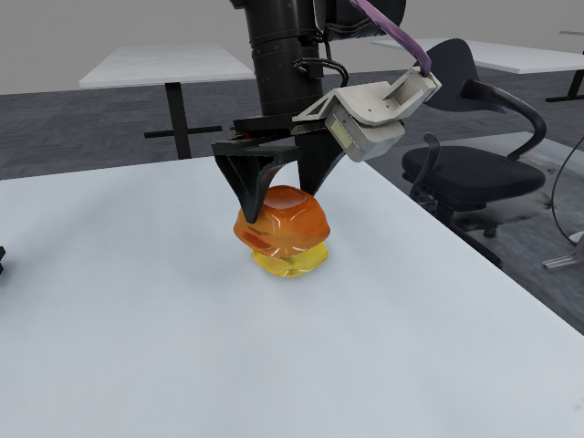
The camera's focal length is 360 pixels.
Operator: What is the depth value of the point at (421, 318), in centimetres? Use a full sentence.
Robot: The z-distance from the camera to the point at (421, 318) is 39.4 cm.
Operator: Is the point at (365, 288) at a shallower depth than the point at (278, 182)?
Robot: yep
Operator: The small orange dish located at (281, 233) is it farther from camera than the point at (255, 21)?
Robot: yep
Operator: ok so the point at (62, 220) and the point at (241, 72), which one is further away from the camera in this shot
Use a full sentence.
Robot: In terms of distance to the camera, between the point at (62, 220) and the point at (241, 72) the larger belongs to the point at (241, 72).
Operator: Estimate, in the real 3D scene, the distance from the small orange dish located at (281, 233) to the point at (466, 413). Give it in centimetres. Use a full sentence.
Robot: The distance of the small orange dish located at (281, 233) from the point at (466, 413) is about 22.2 cm.
Operator: Estimate the camera's range to the point at (466, 413). Give it in centimetres. Use a full sentence.
Robot: From the lens, the point at (466, 413) is about 30.3 cm away.
Operator: Between the point at (62, 220) and the point at (421, 318), what's the distance, in centimetres? Use a full sentence.
Robot: Measured point to point, the point at (62, 220) and the point at (421, 318) are 55.5 cm apart.
